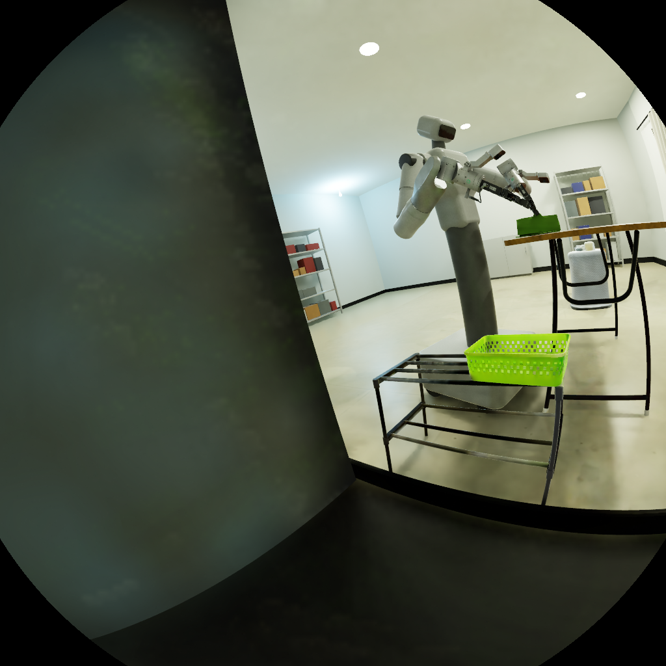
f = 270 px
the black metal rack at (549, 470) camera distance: 45.5 cm
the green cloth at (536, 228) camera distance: 72.8 cm
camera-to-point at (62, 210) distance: 33.6 cm
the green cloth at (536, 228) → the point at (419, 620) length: 122.6 cm
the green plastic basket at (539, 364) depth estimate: 45.9 cm
